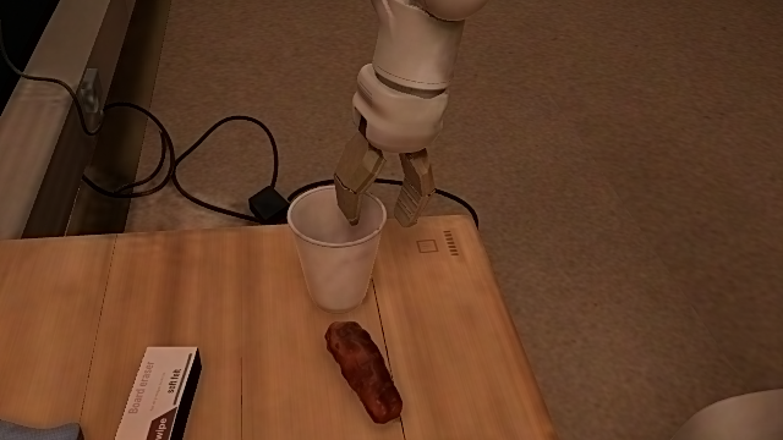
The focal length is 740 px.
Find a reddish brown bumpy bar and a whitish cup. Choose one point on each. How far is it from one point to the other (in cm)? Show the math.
Reddish brown bumpy bar: at (352, 351), depth ≈ 75.1 cm
Whitish cup: at (330, 262), depth ≈ 76.1 cm
Difference across the image ≈ 9.3 cm
Depth difference = 76.1 − 75.1 = 1.0 cm
Total distance = √(difference across the image² + depth difference²) = √(9.3² + 1.0²) = 9.4 cm
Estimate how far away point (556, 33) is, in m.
2.58
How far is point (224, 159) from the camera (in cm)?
188.1
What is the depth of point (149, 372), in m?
0.72
